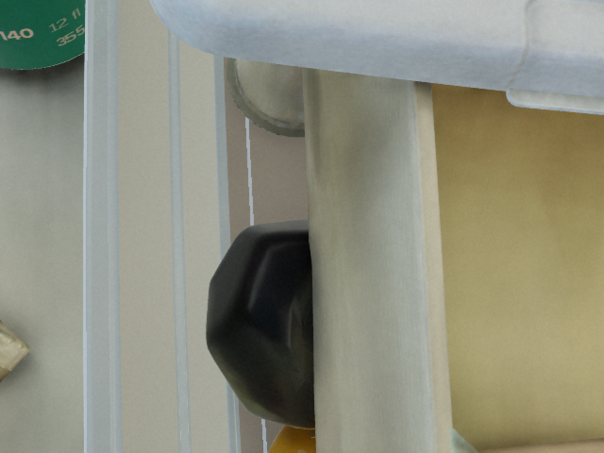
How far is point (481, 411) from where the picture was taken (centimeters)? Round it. 22
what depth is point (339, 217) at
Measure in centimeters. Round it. 19
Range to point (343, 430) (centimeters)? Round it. 18
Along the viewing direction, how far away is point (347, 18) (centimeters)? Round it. 14
